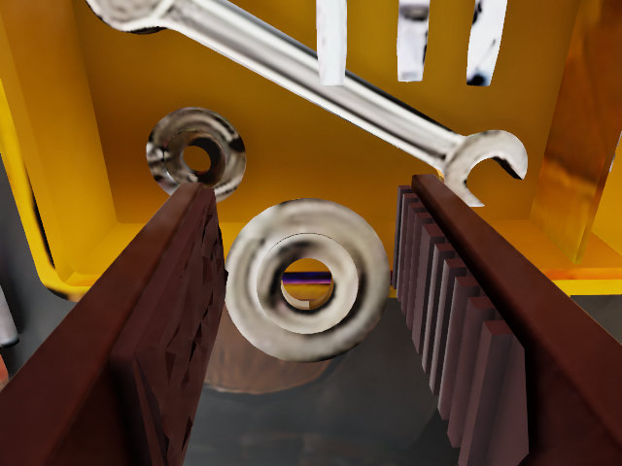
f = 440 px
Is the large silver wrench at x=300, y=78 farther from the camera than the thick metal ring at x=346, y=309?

Yes

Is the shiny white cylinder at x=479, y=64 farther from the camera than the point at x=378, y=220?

No

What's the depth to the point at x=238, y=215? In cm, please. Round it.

Somewhere near 15 cm.

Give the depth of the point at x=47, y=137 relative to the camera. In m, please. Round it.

Estimated at 0.11 m.

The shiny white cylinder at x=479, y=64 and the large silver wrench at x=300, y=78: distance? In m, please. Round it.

I'd say 0.05 m.

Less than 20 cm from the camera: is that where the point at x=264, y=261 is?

Yes

